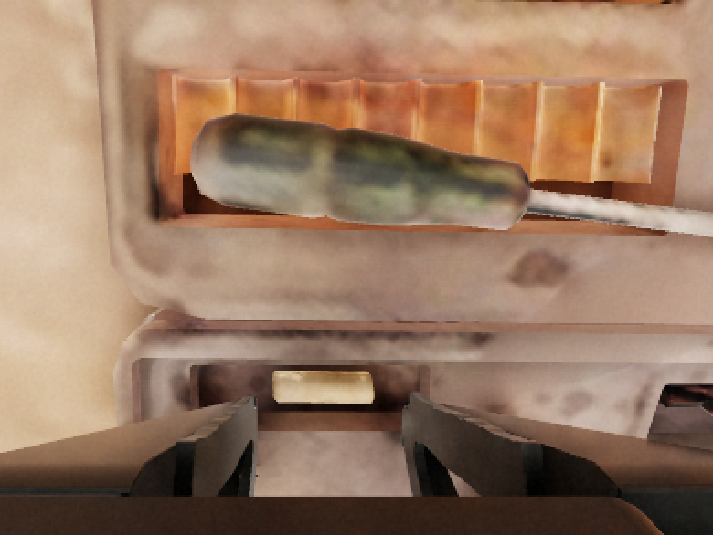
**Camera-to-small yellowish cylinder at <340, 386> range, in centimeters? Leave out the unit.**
13.7

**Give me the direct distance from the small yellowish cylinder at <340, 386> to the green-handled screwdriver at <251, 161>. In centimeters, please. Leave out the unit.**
6.9

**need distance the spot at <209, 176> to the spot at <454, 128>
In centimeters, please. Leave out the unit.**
6.1

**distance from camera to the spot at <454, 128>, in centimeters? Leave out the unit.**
12.2

